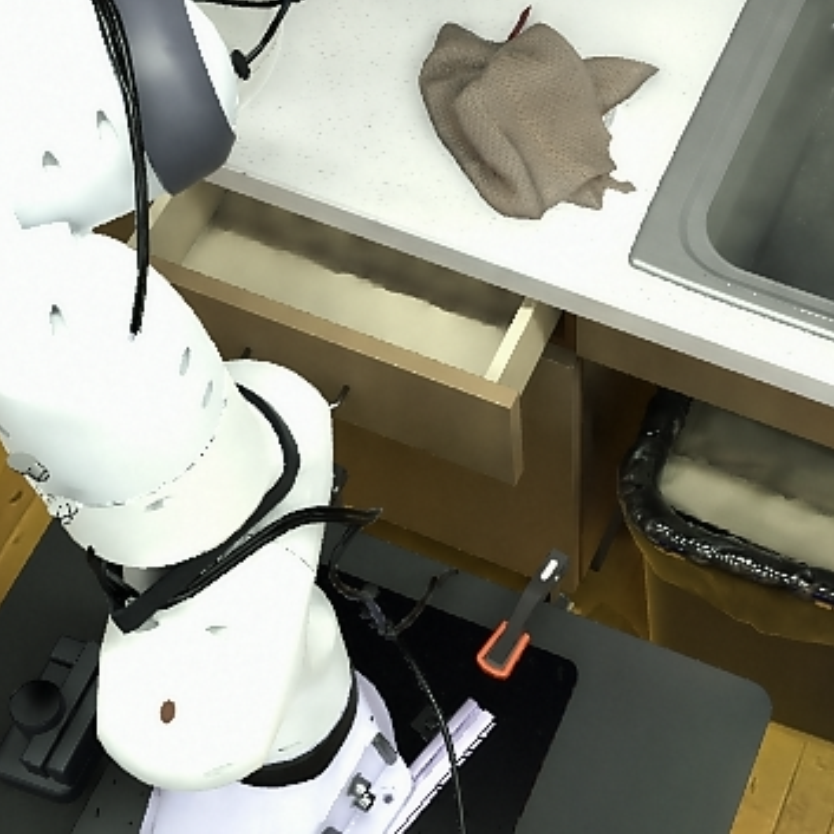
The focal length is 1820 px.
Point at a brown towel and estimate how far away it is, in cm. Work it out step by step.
Pixel: (497, 128)
Opposite edges: (423, 64), (611, 157)
Span in the image = √((611 - 423)² + (157 - 64)²) = 210 px
True span ≈ 19.4 cm
Depth = focal length × true span / span in the image = 1820 × 19.4 / 210 = 168.1 cm
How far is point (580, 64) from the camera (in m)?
1.636
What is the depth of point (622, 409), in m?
2.102
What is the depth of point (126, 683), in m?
0.979
